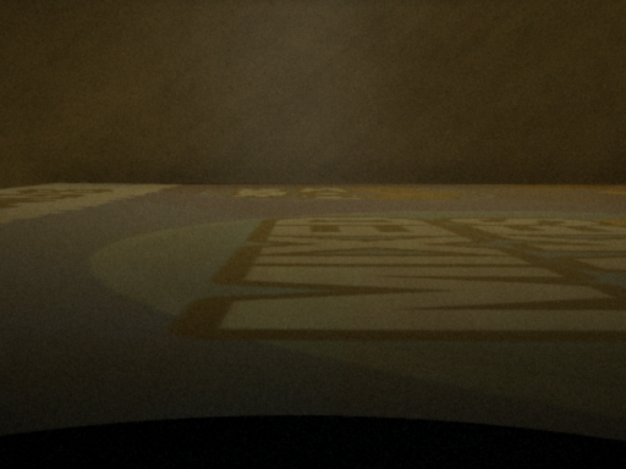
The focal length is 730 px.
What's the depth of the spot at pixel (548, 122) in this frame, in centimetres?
around 22.6 centimetres
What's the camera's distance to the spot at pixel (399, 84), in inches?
around 8.8 inches
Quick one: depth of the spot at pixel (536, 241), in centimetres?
around 6.2 centimetres
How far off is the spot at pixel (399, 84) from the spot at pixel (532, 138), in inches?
around 1.8 inches
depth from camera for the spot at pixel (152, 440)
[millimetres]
around 21 millimetres
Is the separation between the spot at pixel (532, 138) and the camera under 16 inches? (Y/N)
Y
